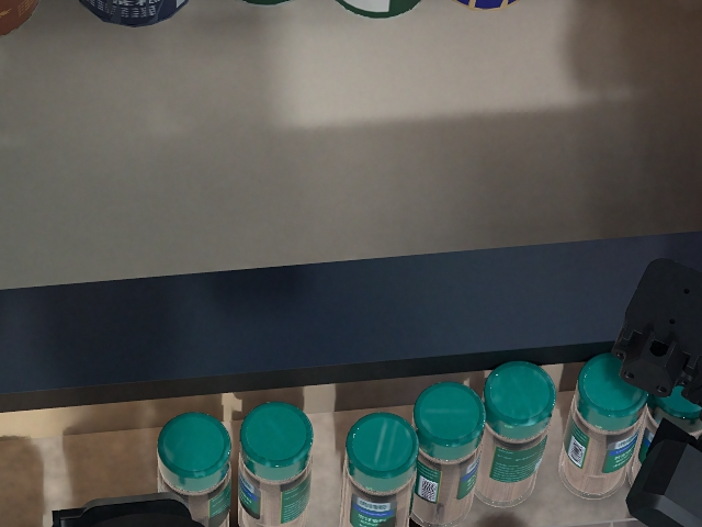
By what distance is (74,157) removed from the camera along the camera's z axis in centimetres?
205.7

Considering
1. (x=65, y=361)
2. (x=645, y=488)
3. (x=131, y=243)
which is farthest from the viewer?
(x=131, y=243)

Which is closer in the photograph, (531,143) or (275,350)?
(275,350)

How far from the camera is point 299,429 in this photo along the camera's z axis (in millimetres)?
1822

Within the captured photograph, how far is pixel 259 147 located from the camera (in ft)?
6.779

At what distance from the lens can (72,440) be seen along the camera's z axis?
1.941 meters

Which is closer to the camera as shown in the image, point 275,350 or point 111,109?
point 275,350

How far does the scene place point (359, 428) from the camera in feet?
5.982

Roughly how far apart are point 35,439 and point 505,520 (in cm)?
28.6

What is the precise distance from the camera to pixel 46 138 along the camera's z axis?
206.3cm

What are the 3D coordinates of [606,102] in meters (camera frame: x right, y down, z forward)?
(0.165, -0.104, 2.094)

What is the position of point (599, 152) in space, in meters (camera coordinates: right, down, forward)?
(0.160, -0.072, 2.075)

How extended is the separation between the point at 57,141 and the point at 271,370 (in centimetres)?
31.2

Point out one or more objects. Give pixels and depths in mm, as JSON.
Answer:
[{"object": "green topped spice jar", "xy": [502, 478], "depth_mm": 1889}]

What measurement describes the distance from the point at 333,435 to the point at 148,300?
174mm

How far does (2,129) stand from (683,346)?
22.85 inches

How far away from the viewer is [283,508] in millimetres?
1859

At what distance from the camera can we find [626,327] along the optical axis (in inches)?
65.41
